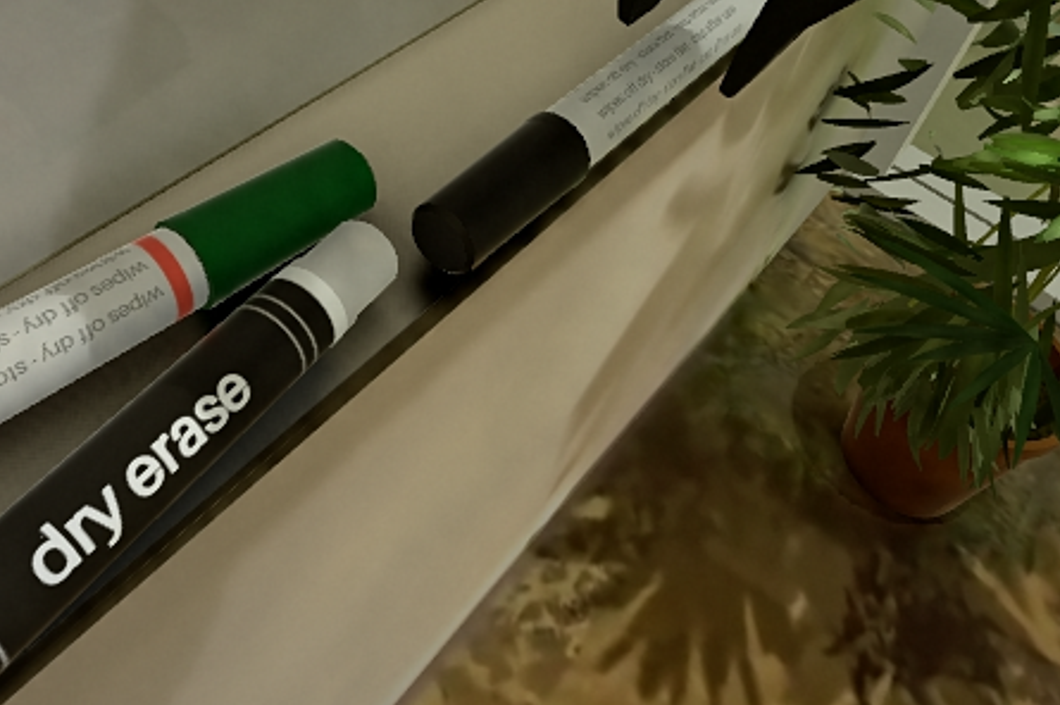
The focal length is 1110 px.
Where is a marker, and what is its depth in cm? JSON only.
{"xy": [634, 86], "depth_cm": 24.8}
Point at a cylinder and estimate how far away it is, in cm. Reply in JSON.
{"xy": [437, 232], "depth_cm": 21.1}
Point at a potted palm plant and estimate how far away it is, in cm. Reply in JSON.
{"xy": [954, 353], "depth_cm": 67.3}
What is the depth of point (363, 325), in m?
0.207
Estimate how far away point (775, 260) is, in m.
1.432
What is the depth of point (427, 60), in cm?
26.5
